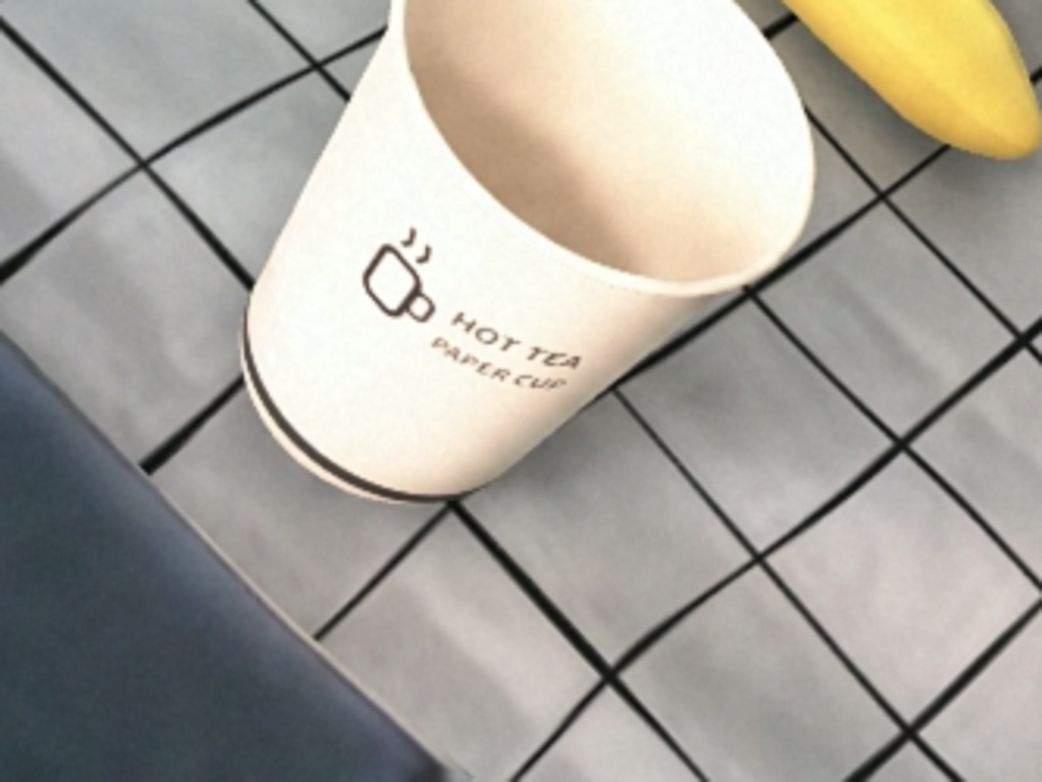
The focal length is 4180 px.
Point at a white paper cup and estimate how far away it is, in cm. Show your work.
Position in the image: (511, 292)
Edge pixels: (331, 136), (700, 310)
Apparent size = sqrt((700 - 331)^2 + (310 - 136)^2) = 408 px
Physical size ≈ 6.5 cm
Distance = focal length * physical size / apparent size = 4180 * 6.5 / 408 = 66.6 cm
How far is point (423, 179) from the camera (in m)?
0.632
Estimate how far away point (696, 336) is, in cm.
74.8
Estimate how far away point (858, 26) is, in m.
0.802
